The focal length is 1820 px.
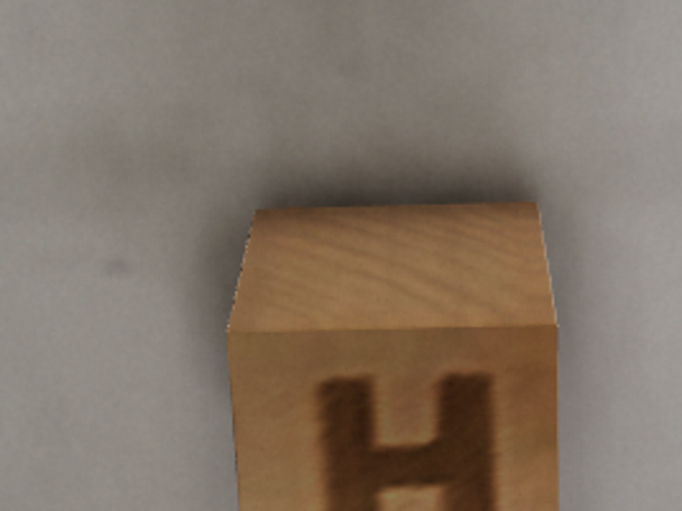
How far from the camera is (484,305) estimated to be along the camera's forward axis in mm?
165

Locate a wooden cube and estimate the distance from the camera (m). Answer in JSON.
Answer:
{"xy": [346, 491], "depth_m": 0.168}

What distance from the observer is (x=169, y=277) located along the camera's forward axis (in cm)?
19.3

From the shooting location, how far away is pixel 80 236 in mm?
192

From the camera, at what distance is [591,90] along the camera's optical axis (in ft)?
0.600

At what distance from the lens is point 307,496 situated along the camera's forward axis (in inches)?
6.65

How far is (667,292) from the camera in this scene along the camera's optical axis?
19.2cm

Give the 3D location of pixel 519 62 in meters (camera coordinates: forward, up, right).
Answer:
(0.182, 0.019, 0.018)

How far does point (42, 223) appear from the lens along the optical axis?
0.628 ft

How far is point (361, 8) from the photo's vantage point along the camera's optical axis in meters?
0.181

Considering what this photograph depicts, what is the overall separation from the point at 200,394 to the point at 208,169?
0.026 metres

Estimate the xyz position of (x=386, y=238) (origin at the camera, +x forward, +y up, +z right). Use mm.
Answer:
(180, 2, 5)
